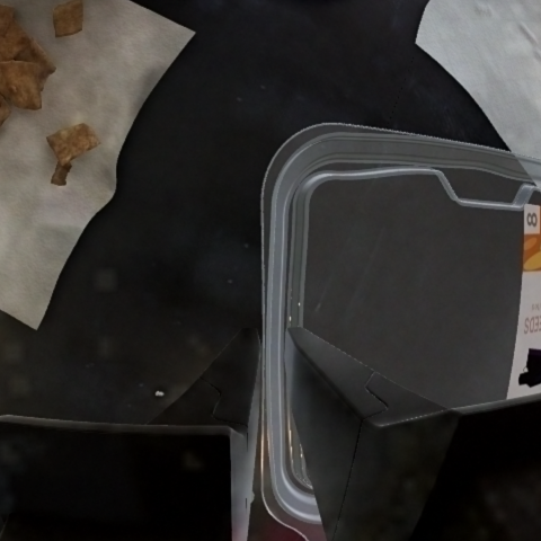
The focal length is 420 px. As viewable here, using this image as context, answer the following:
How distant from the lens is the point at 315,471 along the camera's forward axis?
82 mm

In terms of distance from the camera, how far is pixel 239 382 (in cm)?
7.3

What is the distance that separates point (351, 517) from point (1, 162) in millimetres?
196

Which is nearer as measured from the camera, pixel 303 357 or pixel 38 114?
pixel 303 357

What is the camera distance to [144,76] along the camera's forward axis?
179 mm

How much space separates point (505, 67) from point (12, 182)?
12.52 inches

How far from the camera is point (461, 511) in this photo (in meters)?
0.039

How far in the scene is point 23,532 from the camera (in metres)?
0.035

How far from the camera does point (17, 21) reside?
6.19 inches

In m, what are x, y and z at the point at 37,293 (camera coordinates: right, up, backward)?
(-0.106, -0.011, -0.170)

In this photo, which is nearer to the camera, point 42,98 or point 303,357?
point 303,357

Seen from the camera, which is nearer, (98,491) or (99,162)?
(98,491)

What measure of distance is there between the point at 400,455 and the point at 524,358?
12.7 cm

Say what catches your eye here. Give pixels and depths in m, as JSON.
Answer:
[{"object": "white napkin", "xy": [498, 60], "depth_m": 0.242}]

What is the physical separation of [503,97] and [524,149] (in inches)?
1.54

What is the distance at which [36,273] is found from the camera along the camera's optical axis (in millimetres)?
169

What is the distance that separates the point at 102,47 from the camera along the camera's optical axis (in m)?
0.171

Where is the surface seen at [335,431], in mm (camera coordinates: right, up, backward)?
(12, -29, -71)
